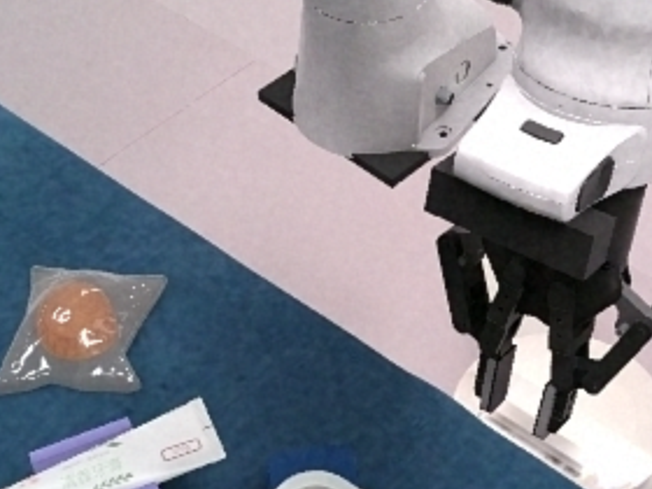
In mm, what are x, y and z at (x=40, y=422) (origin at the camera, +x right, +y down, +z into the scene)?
(-215, 134, 1294)

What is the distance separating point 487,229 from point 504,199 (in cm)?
2.8

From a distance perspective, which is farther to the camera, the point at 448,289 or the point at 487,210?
the point at 448,289

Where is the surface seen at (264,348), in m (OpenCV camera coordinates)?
(-0.048, 0.081, 1.334)

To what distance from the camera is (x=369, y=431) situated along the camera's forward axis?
4.175 feet

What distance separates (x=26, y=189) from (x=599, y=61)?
0.784 metres

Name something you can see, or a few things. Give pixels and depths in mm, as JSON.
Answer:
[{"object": "white tube", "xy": [189, 443], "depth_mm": 1180}, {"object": "brown snack", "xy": [75, 352], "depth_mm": 1313}]

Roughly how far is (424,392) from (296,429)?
0.103 m

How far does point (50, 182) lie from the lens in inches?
58.03

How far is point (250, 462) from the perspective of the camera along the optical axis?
1259 millimetres

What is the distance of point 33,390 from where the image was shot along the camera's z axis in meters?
1.316

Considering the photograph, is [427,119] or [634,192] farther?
[427,119]

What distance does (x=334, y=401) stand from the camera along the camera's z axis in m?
1.294

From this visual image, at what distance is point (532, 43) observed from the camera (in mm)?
813

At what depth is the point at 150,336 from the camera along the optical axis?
53.06 inches

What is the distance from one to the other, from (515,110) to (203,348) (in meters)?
0.577

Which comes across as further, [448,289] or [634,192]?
[448,289]

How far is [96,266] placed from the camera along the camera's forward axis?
1.403 m
